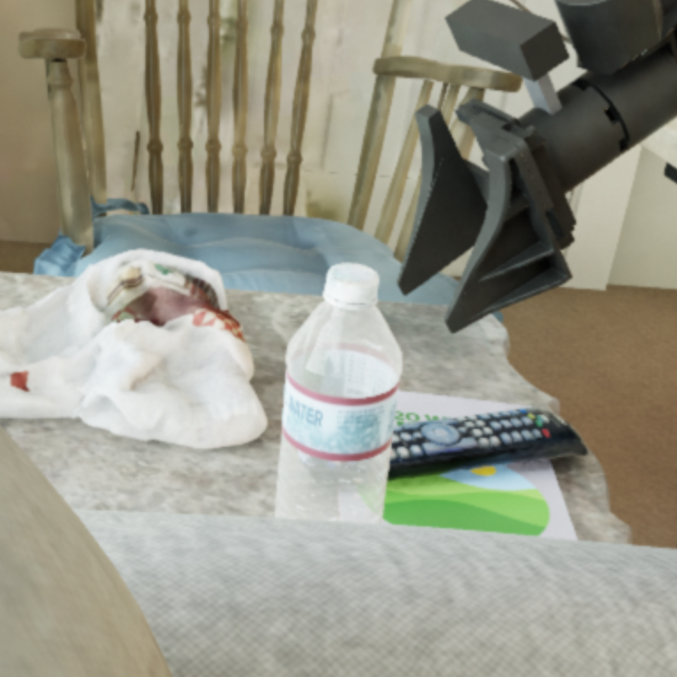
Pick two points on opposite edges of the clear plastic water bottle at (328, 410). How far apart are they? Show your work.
True span ≈ 6.2 cm
Endpoints: (283, 407), (395, 415)
Apparent span = √((395 − 283)² + (415 − 407)²) = 112 px
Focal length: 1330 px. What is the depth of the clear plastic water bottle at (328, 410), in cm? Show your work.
Distance from the camera = focal length × true span ÷ apparent span = 1330 × 6.2 ÷ 112 = 73.6 cm
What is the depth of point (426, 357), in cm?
109.0
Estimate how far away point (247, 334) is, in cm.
110.1
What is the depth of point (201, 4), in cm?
258.4
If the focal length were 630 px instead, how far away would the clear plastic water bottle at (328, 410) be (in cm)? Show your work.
Distance from the camera = focal length × true span ÷ apparent span = 630 × 6.2 ÷ 112 = 34.9 cm
